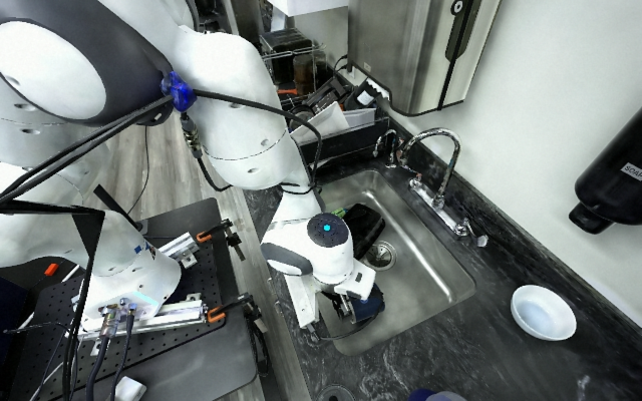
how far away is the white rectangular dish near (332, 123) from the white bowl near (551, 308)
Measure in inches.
29.2
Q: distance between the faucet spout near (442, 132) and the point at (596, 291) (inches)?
17.9
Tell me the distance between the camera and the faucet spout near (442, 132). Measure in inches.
25.1
